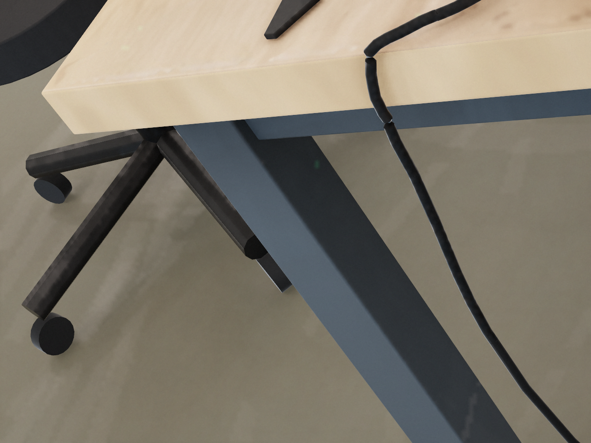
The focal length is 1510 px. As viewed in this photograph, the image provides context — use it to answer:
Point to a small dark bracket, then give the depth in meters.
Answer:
(294, 8), 0.826 meters

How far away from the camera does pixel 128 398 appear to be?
77.44 inches

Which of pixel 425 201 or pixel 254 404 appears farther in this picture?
pixel 254 404

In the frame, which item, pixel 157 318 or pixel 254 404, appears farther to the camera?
pixel 157 318

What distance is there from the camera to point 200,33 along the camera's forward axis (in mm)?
871

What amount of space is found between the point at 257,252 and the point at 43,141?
782 millimetres

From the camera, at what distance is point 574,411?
156.9 centimetres

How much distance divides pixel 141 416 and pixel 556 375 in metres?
0.57

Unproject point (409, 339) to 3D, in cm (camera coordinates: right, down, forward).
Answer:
(8.1, 8.3, 106.8)

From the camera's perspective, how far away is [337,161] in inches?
82.73

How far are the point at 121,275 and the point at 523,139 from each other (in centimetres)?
62.4

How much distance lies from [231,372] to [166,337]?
155mm

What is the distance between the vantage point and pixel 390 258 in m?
1.05

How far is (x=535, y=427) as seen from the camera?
1.58 m

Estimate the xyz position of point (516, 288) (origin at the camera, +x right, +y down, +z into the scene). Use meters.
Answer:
(0.255, 0.077, 1.742)

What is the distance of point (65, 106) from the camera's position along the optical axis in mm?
924

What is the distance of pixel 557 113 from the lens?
81.0 centimetres
